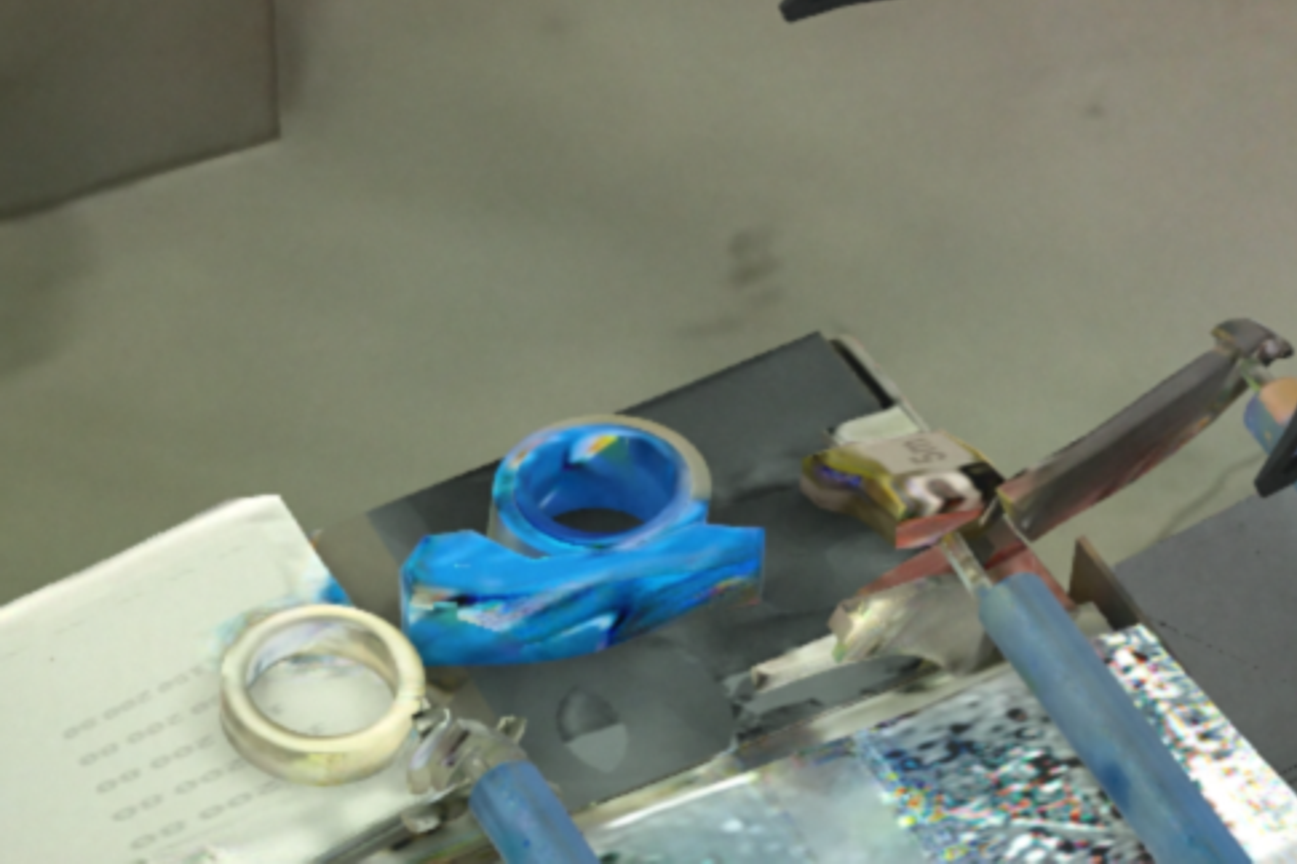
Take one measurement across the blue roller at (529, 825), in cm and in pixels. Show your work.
Real span ≈ 3.6 cm
Endpoints: (497, 847), (561, 805)
Span in the image = √((561 - 497)² + (847 - 805)²) = 77 px
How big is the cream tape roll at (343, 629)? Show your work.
Real span ≈ 9.9 cm
Endpoints: (219, 695), (425, 695)
Span in the image = 425 - 219 = 206 px
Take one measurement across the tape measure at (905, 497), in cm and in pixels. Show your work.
Real span ≈ 5.7 cm
Endpoints: (897, 436), (912, 548)
Span in the image = √((912 - 897)² + (548 - 436)²) = 113 px
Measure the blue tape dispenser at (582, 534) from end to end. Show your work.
Real span ≈ 16.6 cm
Endpoints: (401, 589), (710, 497)
Span in the image = √((710 - 401)² + (589 - 497)²) = 322 px
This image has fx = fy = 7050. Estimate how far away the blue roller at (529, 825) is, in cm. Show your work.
Depth = focal length · real span / span in the image = 7050 · 3.6 / 77 = 329.6 cm
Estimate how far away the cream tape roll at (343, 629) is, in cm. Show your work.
Depth = focal length · real span / span in the image = 7050 · 9.9 / 206 = 338.8 cm
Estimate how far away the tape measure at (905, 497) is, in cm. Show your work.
Depth = focal length · real span / span in the image = 7050 · 5.7 / 113 = 355.6 cm
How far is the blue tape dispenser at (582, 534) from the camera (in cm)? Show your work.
Depth = focal length · real span / span in the image = 7050 · 16.6 / 322 = 363.4 cm
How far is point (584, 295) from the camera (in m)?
4.744
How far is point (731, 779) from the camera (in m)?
3.434
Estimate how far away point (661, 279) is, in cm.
476.0
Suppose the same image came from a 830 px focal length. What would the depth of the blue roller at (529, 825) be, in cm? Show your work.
Depth = focal length · real span / span in the image = 830 · 3.6 / 77 = 38.8 cm
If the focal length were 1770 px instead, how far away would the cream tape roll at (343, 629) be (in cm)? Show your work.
Depth = focal length · real span / span in the image = 1770 · 9.9 / 206 = 85.1 cm
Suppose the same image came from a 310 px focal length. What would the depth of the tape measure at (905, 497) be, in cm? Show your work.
Depth = focal length · real span / span in the image = 310 · 5.7 / 113 = 15.6 cm
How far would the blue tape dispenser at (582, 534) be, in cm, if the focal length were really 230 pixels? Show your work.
Depth = focal length · real span / span in the image = 230 · 16.6 / 322 = 11.9 cm
